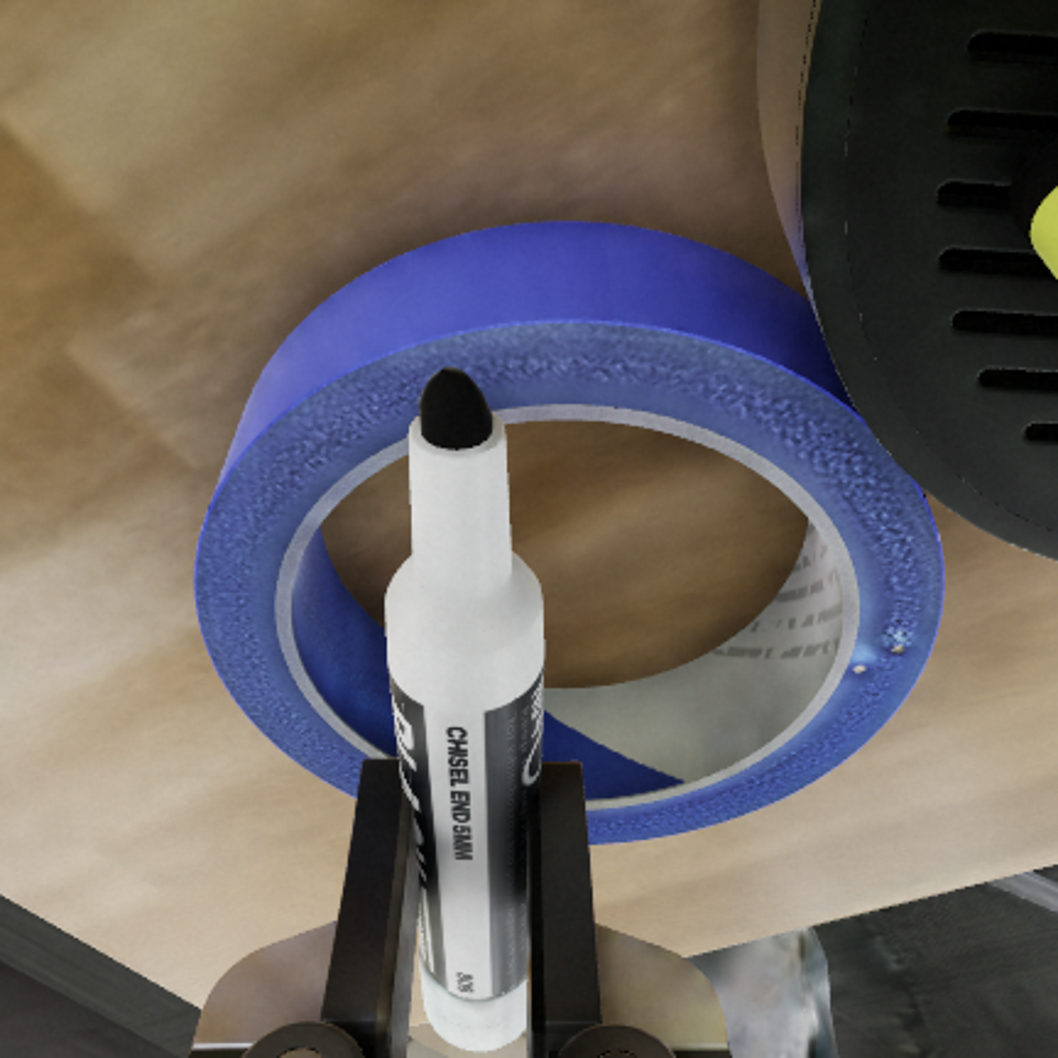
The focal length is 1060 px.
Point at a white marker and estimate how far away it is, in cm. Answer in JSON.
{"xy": [444, 711], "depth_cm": 10.9}
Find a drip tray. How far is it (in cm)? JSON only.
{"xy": [806, 177], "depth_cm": 9.7}
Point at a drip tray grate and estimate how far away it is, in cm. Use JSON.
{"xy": [914, 297], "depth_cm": 10.5}
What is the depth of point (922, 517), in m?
0.13
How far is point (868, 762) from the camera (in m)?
0.21
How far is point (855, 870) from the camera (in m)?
0.23
